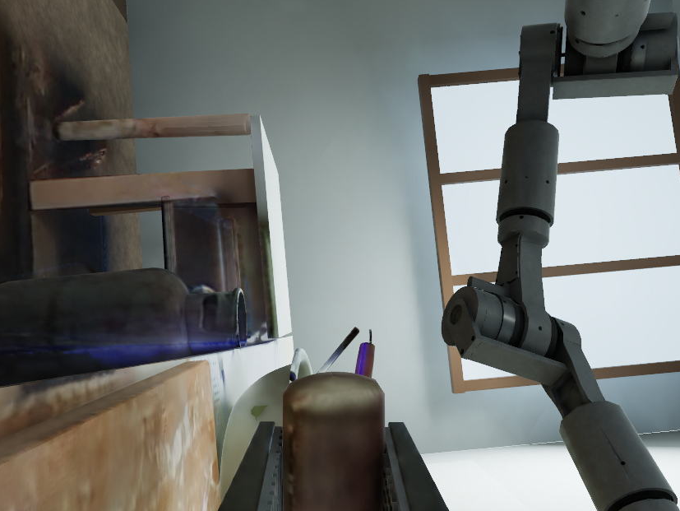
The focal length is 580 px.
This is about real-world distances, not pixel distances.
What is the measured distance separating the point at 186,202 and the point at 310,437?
1.628 metres

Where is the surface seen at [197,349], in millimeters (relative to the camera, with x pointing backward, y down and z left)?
(-1392, 230, 348)

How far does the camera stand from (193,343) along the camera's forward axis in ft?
4.522

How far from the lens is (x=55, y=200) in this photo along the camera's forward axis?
67.51 inches

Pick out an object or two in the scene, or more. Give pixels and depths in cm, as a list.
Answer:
- wok (364, 366): 104.0 cm

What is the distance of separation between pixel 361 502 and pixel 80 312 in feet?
4.243

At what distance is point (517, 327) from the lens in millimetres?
540

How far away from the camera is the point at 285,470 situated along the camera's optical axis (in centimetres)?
15.7

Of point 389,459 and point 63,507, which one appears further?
point 63,507

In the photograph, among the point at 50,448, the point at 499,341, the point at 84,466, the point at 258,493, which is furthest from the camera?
the point at 499,341

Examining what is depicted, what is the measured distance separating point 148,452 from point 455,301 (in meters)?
0.340

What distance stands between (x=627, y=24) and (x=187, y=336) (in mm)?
1097

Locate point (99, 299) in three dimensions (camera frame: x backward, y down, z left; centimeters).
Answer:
(-131.5, 10.2, 55.8)

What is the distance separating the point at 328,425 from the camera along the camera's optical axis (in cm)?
15.1

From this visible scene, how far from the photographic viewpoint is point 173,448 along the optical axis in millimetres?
361

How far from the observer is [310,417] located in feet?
0.495

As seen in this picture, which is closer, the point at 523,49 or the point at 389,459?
the point at 389,459

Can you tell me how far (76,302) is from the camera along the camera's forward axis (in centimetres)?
131.2
